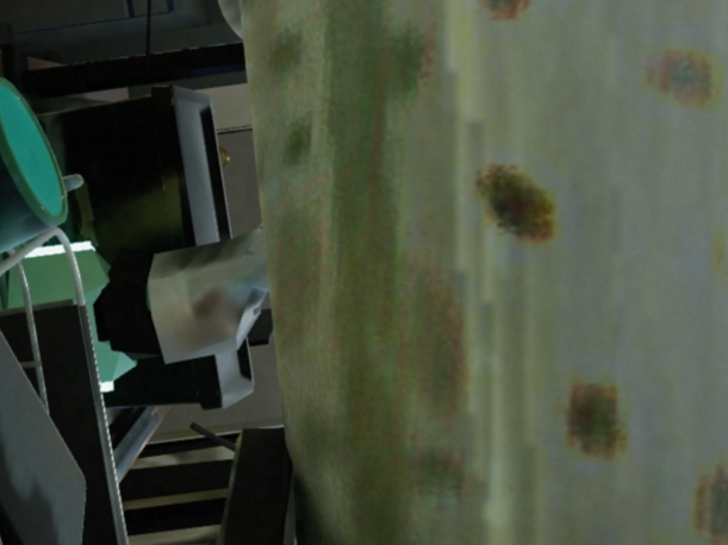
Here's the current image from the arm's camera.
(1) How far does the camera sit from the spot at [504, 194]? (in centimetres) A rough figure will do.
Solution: 12 cm
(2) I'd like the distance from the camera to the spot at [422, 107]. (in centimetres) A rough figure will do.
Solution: 13 cm
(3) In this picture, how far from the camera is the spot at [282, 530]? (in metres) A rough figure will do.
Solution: 0.13 m
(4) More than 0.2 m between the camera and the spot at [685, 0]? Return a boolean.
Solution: false
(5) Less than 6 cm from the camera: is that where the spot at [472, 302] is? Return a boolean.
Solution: false
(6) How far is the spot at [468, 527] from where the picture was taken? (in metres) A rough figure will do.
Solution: 0.12 m
